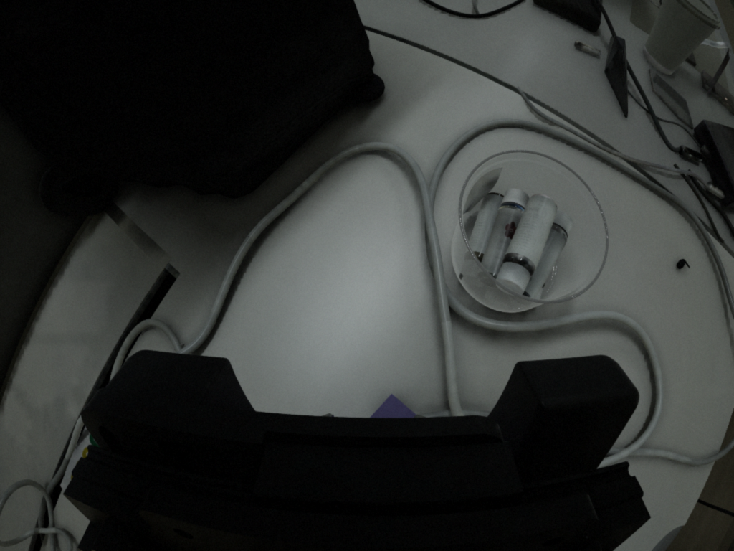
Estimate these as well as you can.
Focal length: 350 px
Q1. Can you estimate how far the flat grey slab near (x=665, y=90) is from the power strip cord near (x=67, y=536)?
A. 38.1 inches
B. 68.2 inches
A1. A

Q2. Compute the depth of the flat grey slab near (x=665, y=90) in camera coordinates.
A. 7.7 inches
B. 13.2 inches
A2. B

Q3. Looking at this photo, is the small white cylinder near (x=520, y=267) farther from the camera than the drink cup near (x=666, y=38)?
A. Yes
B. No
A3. B

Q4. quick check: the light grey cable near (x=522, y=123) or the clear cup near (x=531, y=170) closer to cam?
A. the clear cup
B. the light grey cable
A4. A

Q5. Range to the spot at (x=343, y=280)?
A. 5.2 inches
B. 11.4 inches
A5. B

